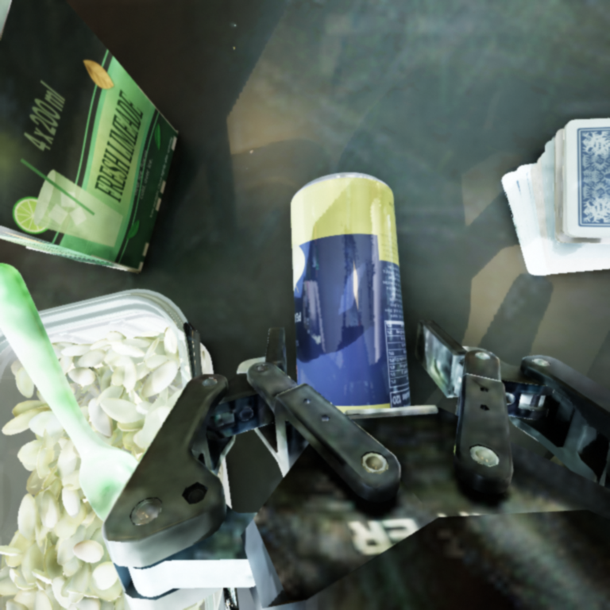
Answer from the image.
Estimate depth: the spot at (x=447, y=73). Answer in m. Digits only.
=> 0.205
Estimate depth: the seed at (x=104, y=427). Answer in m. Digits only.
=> 0.184
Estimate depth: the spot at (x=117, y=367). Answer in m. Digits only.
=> 0.185
